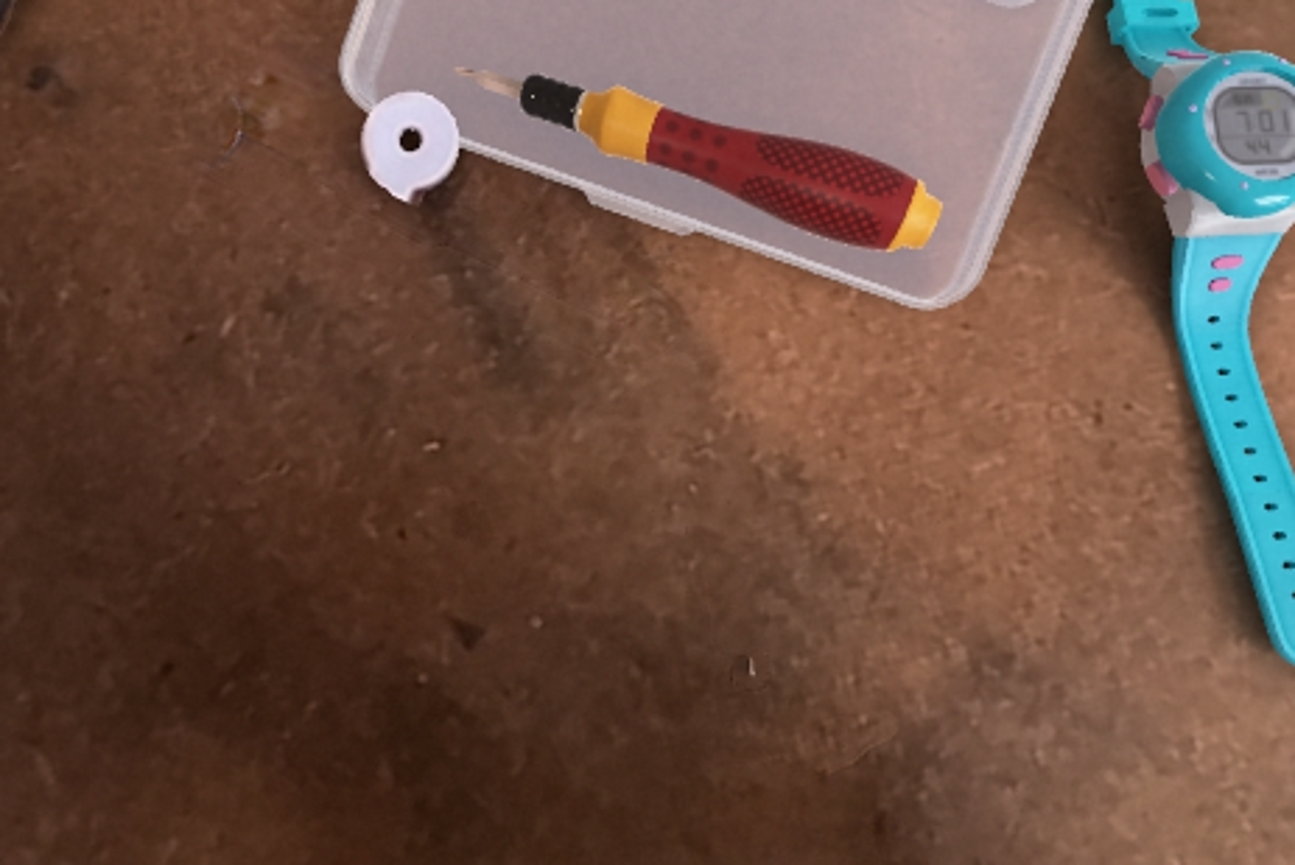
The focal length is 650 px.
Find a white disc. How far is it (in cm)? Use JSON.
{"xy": [409, 113], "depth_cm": 16.3}
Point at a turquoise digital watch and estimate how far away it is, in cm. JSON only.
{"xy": [1229, 194], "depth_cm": 14.8}
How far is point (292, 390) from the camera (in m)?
0.16
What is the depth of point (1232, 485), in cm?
15.4
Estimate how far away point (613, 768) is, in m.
0.15
